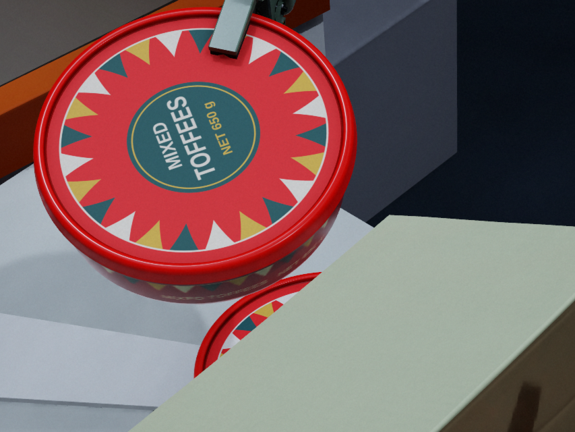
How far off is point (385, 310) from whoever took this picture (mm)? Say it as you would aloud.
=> one thousand ninety-one millimetres
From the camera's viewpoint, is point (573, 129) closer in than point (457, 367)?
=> no
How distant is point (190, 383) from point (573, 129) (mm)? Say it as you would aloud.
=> two thousand twenty-nine millimetres
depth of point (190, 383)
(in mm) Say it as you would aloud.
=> one thousand one hundred seventeen millimetres
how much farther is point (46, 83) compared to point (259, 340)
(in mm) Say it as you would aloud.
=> seven hundred twenty-eight millimetres
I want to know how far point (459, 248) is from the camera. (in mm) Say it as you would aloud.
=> one thousand one hundred twenty-five millimetres
